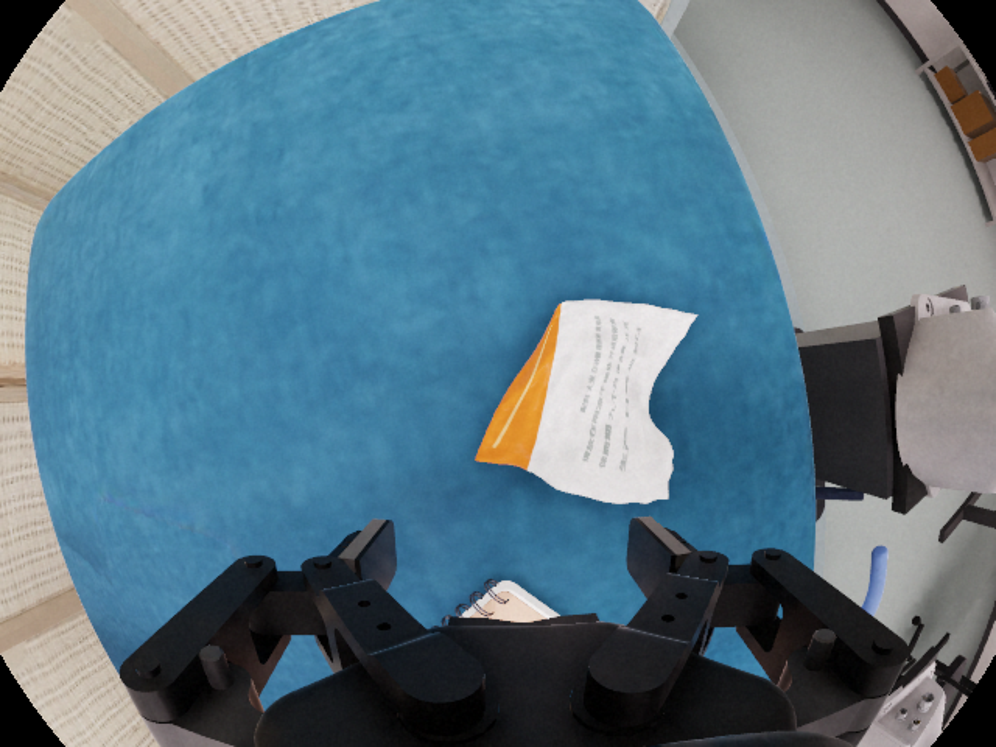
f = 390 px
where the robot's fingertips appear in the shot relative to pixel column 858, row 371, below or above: Below.
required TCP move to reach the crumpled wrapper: Right: 0.032 meters, up: 0.039 meters, forward: 0.034 meters.
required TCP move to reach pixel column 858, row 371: Right: 0.298 meters, up: 0.066 meters, forward: 0.097 meters.
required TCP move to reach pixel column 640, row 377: Right: 0.062 meters, up: 0.061 meters, forward: 0.041 meters.
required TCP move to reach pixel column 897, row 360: Right: 0.307 meters, up: 0.073 meters, forward: 0.057 meters.
